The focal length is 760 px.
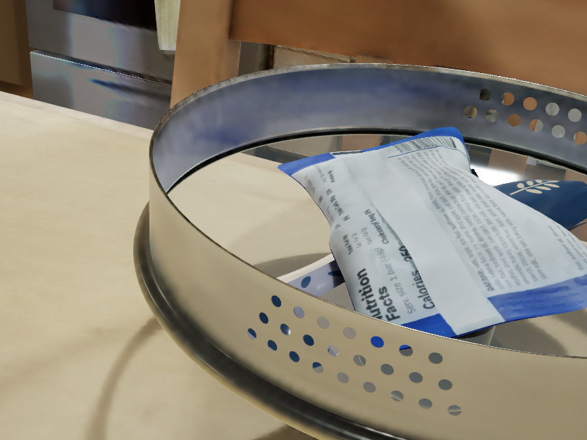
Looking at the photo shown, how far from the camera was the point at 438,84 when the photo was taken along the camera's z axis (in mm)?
324

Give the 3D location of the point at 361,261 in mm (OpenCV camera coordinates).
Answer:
(18, 11, 205)

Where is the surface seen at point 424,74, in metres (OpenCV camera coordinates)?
(0.056, -0.062, 0.322)

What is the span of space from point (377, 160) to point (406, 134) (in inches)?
3.08

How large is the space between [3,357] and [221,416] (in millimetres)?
78

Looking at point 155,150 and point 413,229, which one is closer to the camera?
point 413,229

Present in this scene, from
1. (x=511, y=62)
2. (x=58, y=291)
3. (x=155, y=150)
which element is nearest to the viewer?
(x=155, y=150)

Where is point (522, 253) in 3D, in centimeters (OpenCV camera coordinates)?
(6.2, 0.9, 20.3)

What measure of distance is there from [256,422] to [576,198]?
14.3 cm

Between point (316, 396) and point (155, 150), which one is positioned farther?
point (155, 150)

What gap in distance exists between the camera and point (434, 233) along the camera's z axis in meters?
0.212

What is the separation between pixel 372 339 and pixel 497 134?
0.173 metres

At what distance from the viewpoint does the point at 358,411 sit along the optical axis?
0.164 m

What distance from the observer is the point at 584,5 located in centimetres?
42.1

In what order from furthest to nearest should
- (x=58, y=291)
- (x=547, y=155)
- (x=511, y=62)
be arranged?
(x=511, y=62), (x=547, y=155), (x=58, y=291)

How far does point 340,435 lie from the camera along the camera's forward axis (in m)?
0.164

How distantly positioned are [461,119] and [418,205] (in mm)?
120

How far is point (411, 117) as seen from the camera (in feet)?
1.087

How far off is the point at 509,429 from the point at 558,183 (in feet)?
0.495

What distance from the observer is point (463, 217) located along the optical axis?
215 mm

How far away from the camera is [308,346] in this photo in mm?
164

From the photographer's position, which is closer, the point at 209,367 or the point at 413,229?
the point at 209,367

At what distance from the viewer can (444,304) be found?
192 mm
